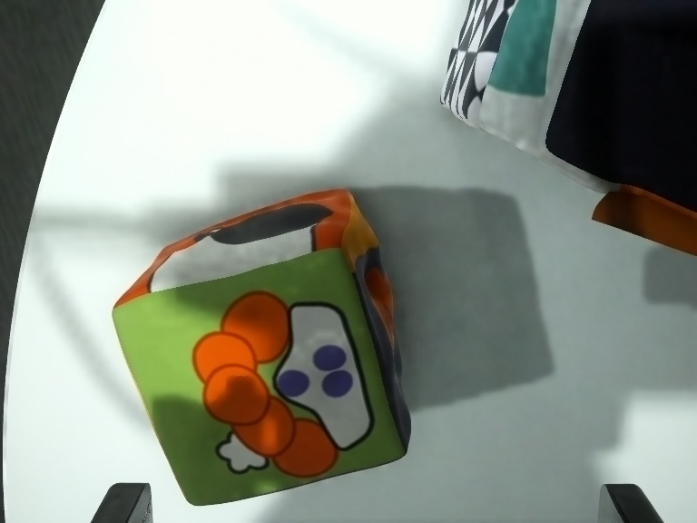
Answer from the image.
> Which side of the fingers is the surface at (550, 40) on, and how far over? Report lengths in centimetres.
Right 3.5 cm
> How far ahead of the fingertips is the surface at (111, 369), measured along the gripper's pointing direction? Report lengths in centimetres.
16.7 cm
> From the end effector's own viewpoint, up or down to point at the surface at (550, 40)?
Up
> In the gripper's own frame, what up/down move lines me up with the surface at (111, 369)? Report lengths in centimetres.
Down 4.0 cm
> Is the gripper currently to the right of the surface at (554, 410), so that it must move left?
No
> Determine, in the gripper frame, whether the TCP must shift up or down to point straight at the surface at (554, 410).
Down
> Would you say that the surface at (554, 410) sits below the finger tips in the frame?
No
